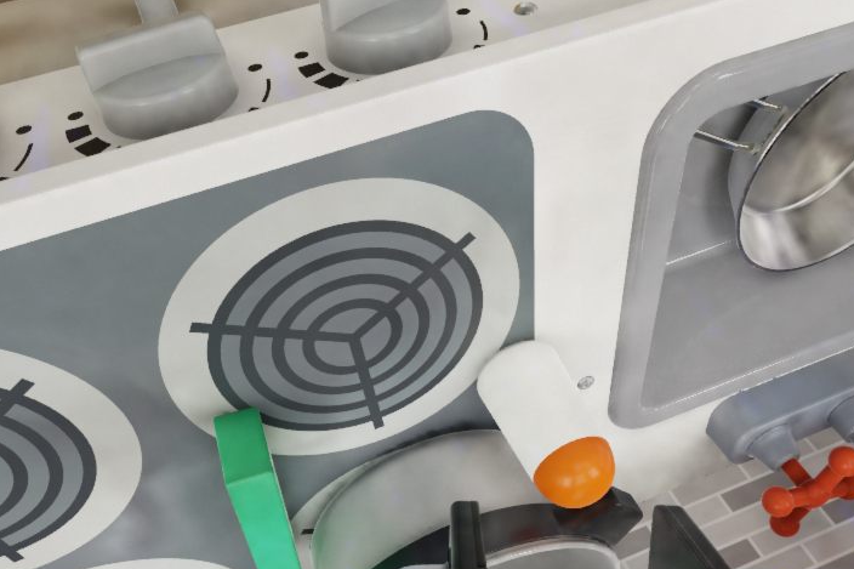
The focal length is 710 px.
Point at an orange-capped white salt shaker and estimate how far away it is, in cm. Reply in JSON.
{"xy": [556, 420], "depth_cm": 23.7}
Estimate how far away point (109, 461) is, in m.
0.229
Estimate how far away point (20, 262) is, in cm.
17.1
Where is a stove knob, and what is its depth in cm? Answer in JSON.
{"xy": [385, 20], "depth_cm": 20.8}
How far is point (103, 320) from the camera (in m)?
0.191
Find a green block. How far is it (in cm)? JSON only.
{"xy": [254, 508], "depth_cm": 22.5}
